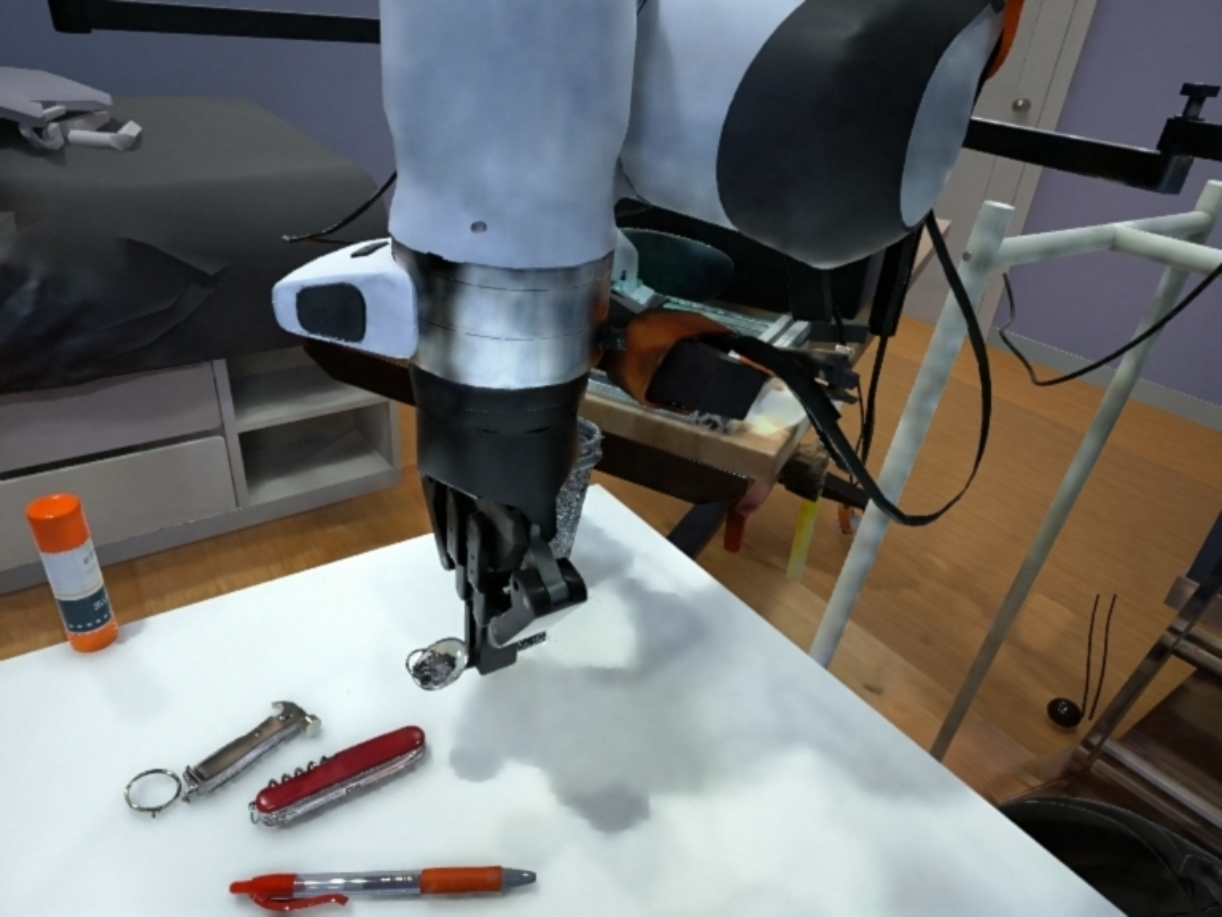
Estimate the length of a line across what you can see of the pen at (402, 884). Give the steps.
Real size ≈ 14.7 cm
Edge pixels: (223, 893), (535, 879)
Apparent size = √((535 - 223)² + (893 - 879)²) = 312 px
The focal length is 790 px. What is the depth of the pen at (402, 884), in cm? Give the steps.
Depth = focal length · real size / apparent size = 790 · 14.7 / 312 = 37.2 cm
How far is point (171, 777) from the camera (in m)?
0.430
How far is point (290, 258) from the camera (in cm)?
164.3
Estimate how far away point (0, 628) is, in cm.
151.9
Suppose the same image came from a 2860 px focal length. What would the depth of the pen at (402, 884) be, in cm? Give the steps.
Depth = focal length · real size / apparent size = 2860 · 14.7 / 312 = 134.8 cm
